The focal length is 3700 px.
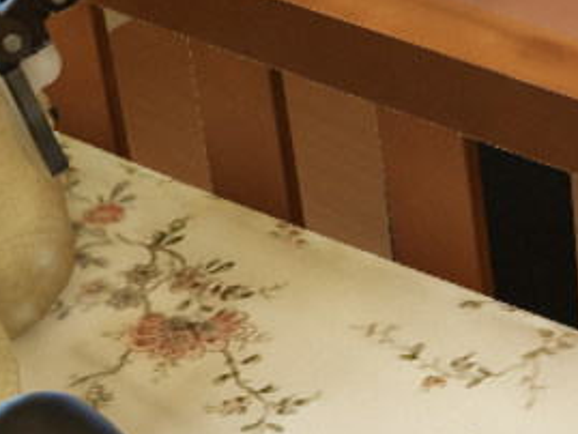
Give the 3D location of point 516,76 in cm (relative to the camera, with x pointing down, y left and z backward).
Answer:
(-4.5, -7.3, -118.3)

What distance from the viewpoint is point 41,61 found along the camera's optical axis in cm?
106.3

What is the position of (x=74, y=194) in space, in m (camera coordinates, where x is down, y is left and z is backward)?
(-0.008, 0.078, -1.334)

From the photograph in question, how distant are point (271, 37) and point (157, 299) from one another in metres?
0.10

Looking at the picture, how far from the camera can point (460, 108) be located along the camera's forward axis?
4.071ft

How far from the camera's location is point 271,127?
1.32 meters

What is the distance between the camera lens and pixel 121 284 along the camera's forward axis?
1.28 metres

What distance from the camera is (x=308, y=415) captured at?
3.933 feet

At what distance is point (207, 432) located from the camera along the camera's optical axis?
1197 mm

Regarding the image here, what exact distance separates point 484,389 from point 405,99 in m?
0.11

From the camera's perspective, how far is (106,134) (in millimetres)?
1390

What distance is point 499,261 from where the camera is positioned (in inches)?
76.72

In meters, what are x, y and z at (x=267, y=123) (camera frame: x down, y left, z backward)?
(-0.033, 0.008, -1.319)

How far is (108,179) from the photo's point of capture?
1340 mm
